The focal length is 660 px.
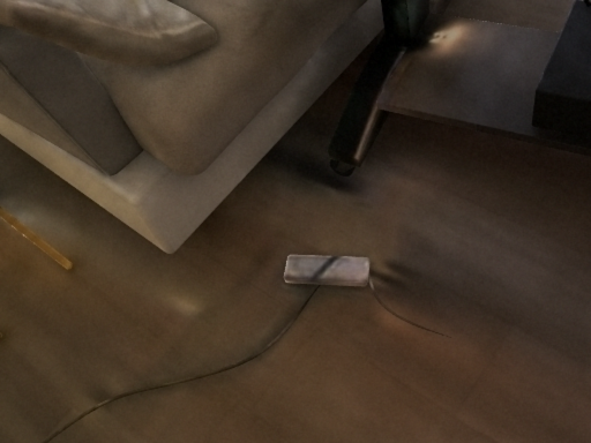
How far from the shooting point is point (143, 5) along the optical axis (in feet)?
3.414

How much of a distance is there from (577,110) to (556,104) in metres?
0.034

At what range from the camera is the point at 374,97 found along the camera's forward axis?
4.256 ft

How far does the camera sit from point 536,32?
1.285 metres

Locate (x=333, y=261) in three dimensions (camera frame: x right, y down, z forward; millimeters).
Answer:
(71, 75, 1236)

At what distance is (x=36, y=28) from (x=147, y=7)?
0.233 meters

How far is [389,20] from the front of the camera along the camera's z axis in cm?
130.7

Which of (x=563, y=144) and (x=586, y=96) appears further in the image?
(x=563, y=144)

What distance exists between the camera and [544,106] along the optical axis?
110.6 cm

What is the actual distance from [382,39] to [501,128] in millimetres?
350

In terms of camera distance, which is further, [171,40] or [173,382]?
[173,382]

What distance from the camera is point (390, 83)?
129.1 centimetres

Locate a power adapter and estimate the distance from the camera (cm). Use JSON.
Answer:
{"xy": [305, 263], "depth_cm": 124.7}

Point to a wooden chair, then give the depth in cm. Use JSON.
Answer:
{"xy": [53, 255], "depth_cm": 136.3}

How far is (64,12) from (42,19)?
0.139 feet

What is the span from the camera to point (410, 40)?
133.0 cm

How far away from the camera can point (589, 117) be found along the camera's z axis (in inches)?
42.43

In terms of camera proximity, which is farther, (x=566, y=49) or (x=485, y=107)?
(x=485, y=107)

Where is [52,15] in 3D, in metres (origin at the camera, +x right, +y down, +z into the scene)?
(-0.321, -0.272, 0.866)
